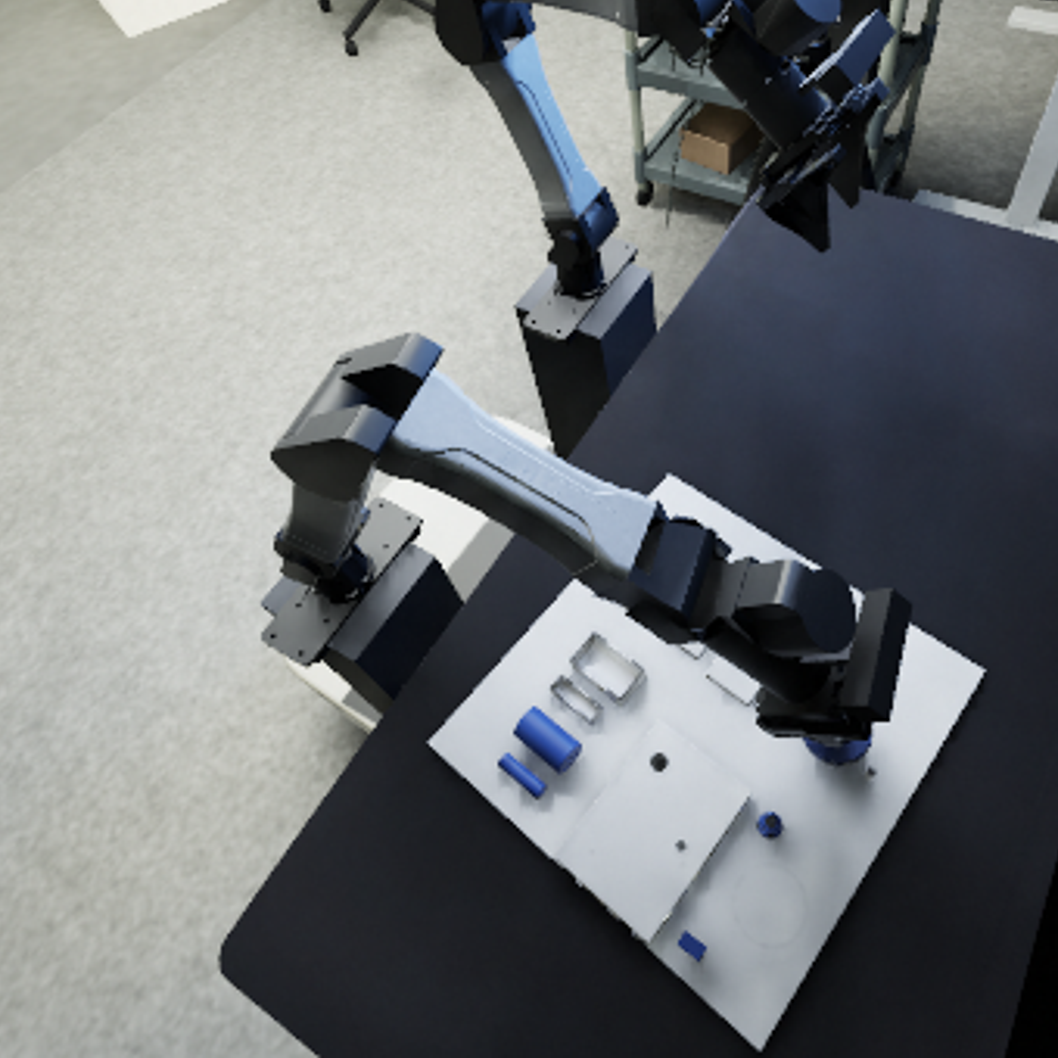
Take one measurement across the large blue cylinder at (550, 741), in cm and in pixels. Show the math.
Real span ≈ 6.1 cm
Edges: (523, 718), (573, 761)
Apparent span = √((573 − 523)² + (761 − 718)²) = 66 px
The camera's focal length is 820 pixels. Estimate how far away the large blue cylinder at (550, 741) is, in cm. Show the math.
Depth = focal length × real span / apparent span = 820 × 6.1 / 66 = 75.8 cm
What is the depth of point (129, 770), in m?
1.68
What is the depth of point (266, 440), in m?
2.13
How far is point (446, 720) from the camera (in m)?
0.81
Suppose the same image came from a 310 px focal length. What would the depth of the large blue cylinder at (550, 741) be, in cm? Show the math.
Depth = focal length × real span / apparent span = 310 × 6.1 / 66 = 28.7 cm
